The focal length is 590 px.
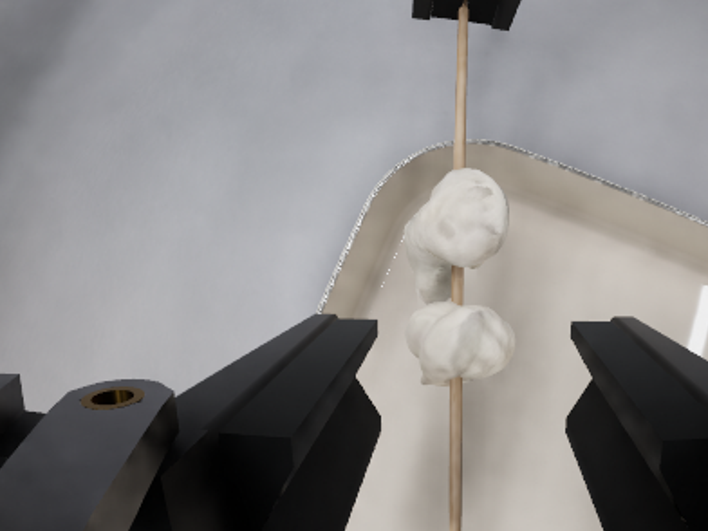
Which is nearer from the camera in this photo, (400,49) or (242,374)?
(242,374)

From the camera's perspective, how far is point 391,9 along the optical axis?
20.0 cm

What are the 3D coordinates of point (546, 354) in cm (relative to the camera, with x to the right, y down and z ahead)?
(5.2, 2.5, 15.3)

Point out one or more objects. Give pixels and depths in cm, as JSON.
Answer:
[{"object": "tan wooden skewer", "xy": [457, 398], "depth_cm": 11.3}]

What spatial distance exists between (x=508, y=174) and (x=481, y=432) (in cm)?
7.3

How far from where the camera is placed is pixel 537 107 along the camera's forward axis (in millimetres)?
178

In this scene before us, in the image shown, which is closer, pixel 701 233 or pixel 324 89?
pixel 701 233

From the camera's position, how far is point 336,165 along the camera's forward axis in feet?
0.61

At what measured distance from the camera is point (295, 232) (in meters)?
0.18

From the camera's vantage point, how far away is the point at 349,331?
96mm

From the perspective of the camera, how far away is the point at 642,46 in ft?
0.59

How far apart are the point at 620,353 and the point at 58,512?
0.07m

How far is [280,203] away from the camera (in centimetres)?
18.5

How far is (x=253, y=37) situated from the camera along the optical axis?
20.7cm

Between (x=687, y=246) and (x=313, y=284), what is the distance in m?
0.11

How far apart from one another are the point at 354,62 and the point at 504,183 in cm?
7.0

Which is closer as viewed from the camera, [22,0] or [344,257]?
[344,257]

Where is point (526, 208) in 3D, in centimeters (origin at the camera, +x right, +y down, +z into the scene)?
(5.0, -1.7, 16.6)
